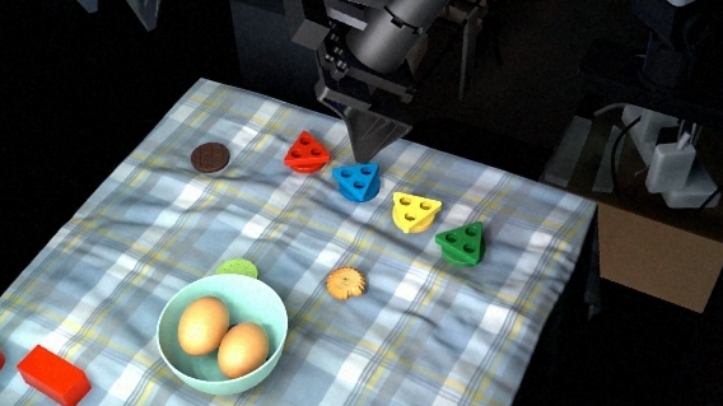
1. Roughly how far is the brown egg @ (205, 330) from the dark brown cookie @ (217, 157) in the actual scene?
0.271 metres.
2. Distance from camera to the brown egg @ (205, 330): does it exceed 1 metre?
No.
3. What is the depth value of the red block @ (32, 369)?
0.844 metres.
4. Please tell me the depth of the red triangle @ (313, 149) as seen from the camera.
1.043 metres.
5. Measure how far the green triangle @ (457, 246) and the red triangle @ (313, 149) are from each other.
0.208 metres.
